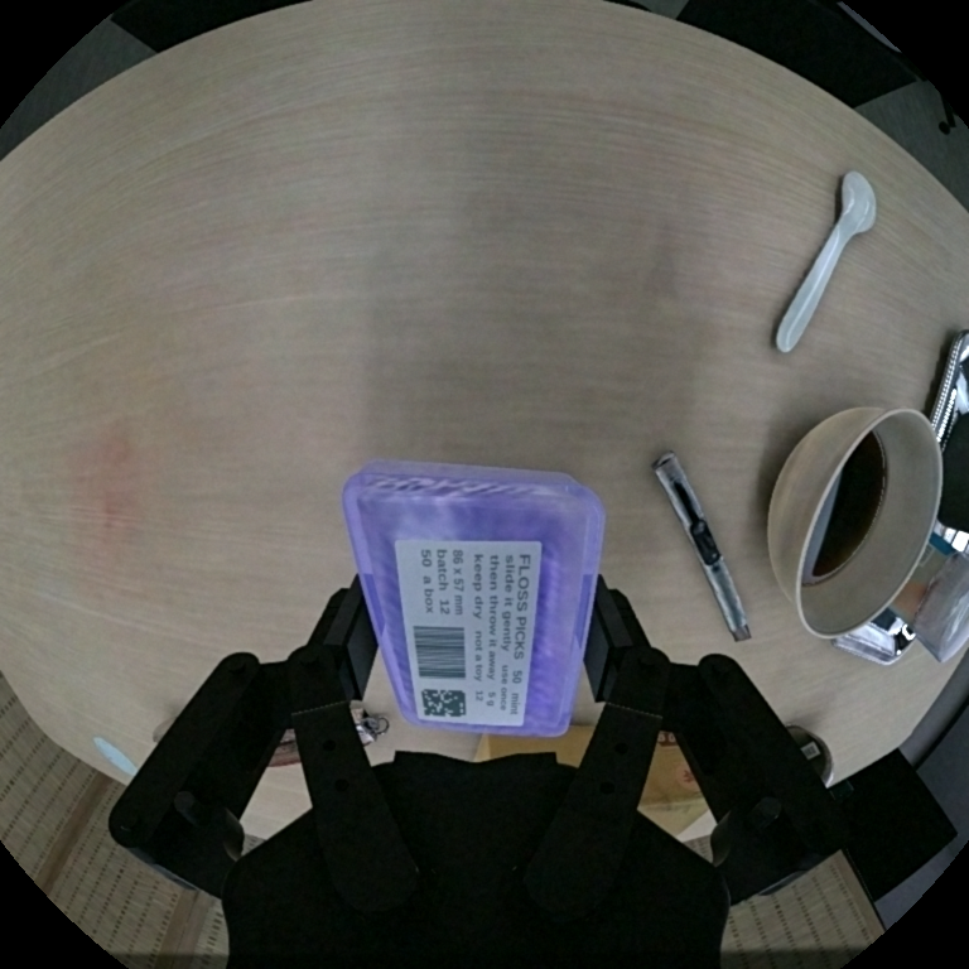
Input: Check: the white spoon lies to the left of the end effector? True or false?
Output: false
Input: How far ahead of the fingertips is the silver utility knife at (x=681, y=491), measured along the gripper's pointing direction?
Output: 0.055 metres
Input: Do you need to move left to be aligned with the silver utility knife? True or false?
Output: false
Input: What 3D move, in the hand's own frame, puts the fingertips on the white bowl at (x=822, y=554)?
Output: right by 0.188 metres; down by 0.016 metres; forward by 0.039 metres
